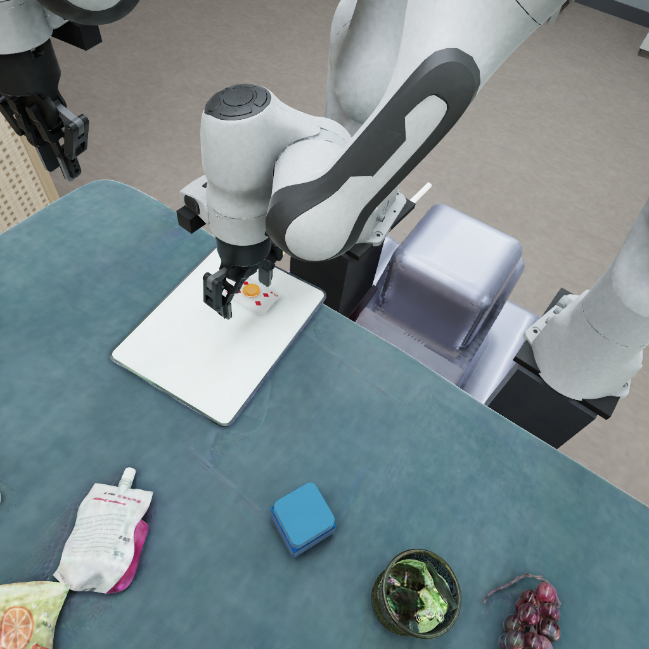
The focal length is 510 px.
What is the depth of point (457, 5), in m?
0.413
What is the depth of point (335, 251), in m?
0.541
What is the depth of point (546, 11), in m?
0.422
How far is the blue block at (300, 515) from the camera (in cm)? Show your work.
Actual span ~ 7.7 cm
Endpoints: (288, 493), (316, 543)
Span in the image = sqrt((316 - 288)**2 + (543 - 493)**2) = 57 px
Depth = focal length * actual span / span in the image = 510 * 7.7 / 57 = 68.9 cm
